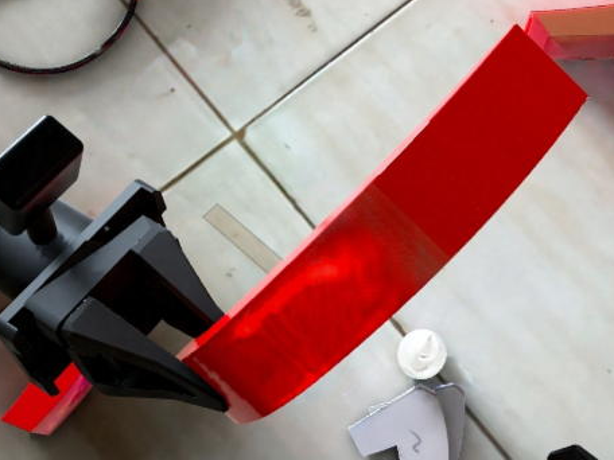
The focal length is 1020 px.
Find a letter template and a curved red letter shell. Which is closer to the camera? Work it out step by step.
Letter template: pixel (420, 421), depth ≈ 70.7 cm
Curved red letter shell: pixel (282, 323), depth ≈ 40.9 cm
Compare the depths: 40.9 < 70.7
Closer: curved red letter shell
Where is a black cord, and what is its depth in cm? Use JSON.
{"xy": [124, 22], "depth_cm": 78.9}
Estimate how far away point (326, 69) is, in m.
0.78
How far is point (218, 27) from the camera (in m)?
0.79
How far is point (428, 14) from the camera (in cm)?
79.3
